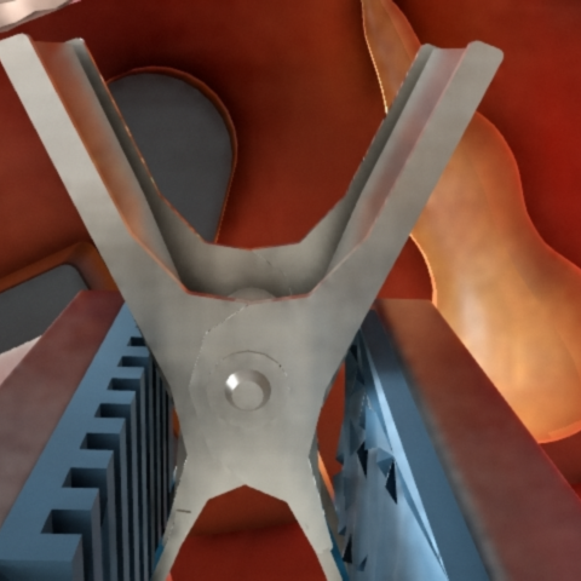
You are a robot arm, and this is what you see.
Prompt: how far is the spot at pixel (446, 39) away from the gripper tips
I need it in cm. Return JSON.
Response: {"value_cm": 16.2}

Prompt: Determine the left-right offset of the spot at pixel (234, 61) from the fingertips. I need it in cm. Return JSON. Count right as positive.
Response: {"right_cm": -0.7}

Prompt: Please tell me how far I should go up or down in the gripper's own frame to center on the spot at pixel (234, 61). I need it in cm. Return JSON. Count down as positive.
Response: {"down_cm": -3.1}

